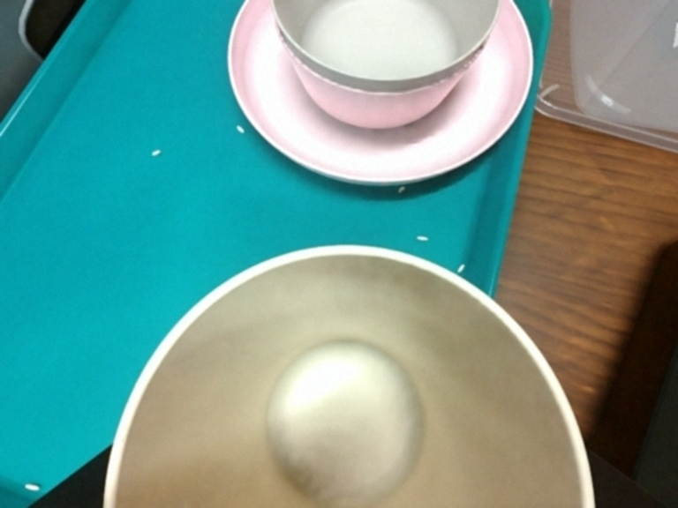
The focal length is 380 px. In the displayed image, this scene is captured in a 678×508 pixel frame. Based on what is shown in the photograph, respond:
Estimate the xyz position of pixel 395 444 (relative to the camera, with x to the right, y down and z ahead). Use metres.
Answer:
(0.020, 0.067, 0.134)

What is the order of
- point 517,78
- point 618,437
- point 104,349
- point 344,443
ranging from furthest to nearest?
point 517,78 → point 104,349 → point 618,437 → point 344,443

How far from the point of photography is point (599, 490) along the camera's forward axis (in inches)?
2.38

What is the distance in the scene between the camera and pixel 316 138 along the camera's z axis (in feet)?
0.77

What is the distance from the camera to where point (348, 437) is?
13.5 cm

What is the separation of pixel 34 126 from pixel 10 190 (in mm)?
43

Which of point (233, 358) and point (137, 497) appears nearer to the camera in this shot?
point (137, 497)

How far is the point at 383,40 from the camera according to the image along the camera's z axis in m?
0.24

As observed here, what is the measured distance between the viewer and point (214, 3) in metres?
0.27

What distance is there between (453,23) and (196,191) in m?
0.19

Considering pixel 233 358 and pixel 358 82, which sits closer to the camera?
pixel 233 358

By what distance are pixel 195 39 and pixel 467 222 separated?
0.22 meters

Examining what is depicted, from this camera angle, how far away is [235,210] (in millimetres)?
224

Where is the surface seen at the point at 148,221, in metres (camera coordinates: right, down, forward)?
(-0.113, -0.019, 0.223)

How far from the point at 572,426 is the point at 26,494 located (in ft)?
0.78

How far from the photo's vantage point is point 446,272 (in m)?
0.07

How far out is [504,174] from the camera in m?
0.22
